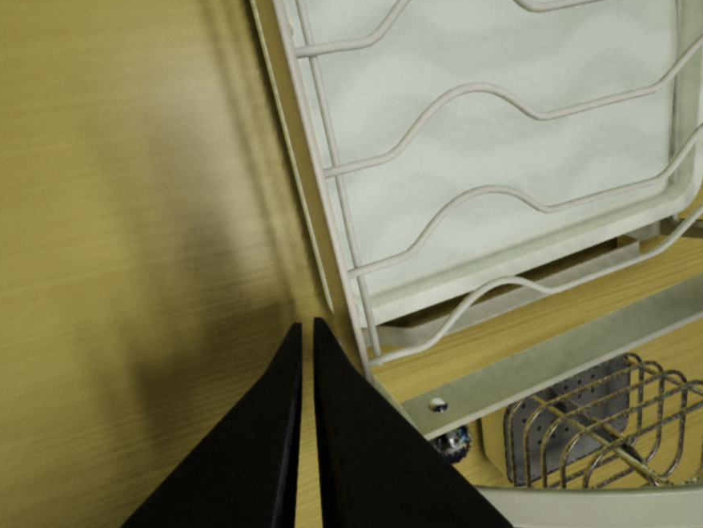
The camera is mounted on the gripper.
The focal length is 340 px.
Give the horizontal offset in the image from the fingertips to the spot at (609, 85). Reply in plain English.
Roughly 16.3 cm to the right.
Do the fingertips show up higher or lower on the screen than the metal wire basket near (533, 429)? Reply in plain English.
In the picture, the fingertips appear higher than the metal wire basket near (533, 429).
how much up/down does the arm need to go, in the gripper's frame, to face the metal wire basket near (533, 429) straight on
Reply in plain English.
A correction of 13.1 cm down.
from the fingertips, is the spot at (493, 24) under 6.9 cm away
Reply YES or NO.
NO
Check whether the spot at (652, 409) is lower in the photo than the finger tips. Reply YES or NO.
YES.
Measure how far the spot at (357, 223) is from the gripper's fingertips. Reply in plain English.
The spot at (357, 223) is 6.8 cm away.
